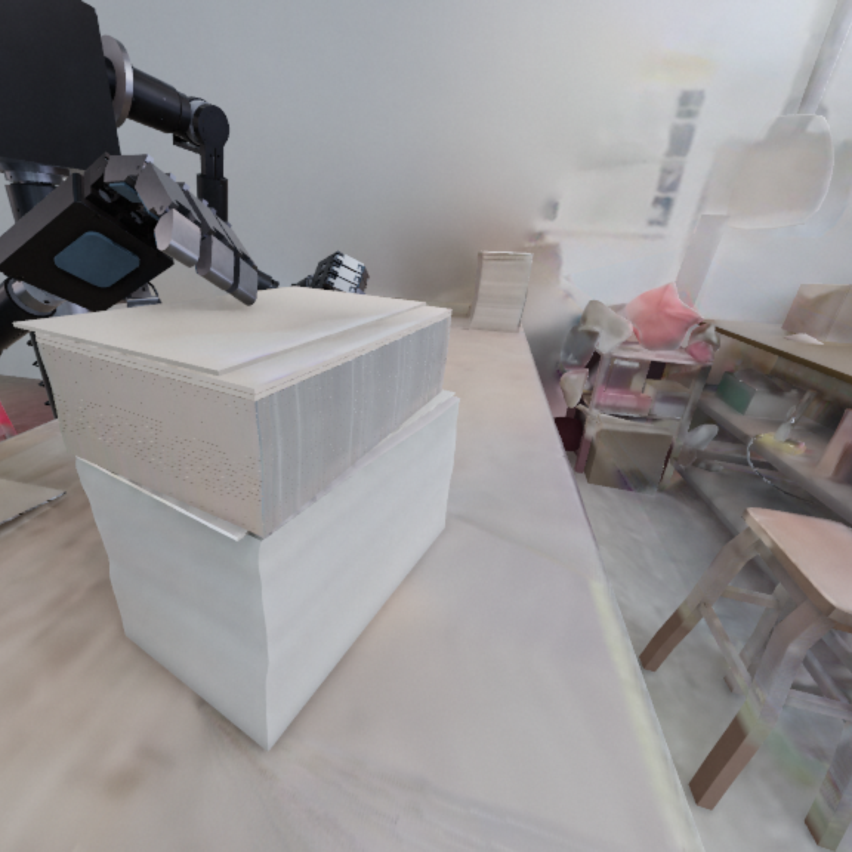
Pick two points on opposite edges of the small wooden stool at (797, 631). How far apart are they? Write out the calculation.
Actual size ≈ 69.6 cm
Edges: (710, 810), (849, 526)
Size in the image = √((849 - 710)² + (810 - 526)²) = 316 px
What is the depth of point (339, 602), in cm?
33.9
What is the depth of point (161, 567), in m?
0.303
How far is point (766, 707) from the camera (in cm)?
84.1
